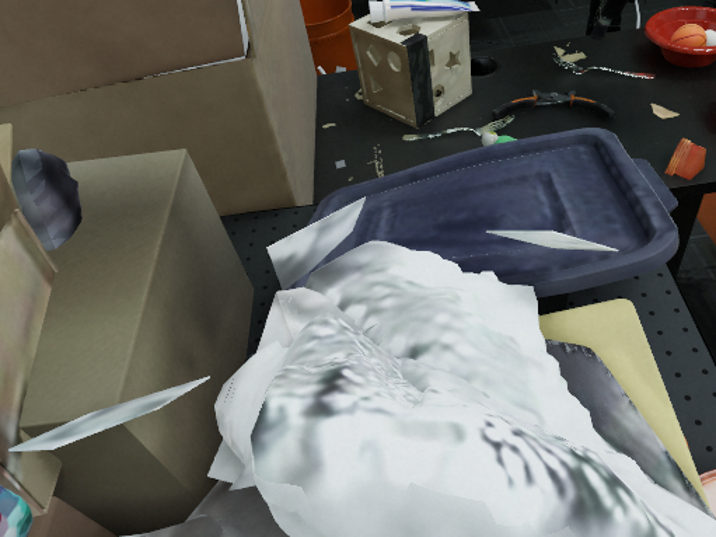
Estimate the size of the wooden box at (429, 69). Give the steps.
True size ≈ 19.5 cm
Edge pixels: (358, 73), (470, 67)
Apparent size = √((470 - 358)² + (73 - 67)²) = 112 px
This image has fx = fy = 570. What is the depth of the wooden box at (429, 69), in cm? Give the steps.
Distance = focal length × true size / apparent size = 570 × 19.5 / 112 = 99.2 cm
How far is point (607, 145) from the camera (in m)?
0.633
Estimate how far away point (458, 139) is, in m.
0.955
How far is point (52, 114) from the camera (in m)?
0.607
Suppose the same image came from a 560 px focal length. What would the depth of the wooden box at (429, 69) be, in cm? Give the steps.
Distance = focal length × true size / apparent size = 560 × 19.5 / 112 = 97.5 cm
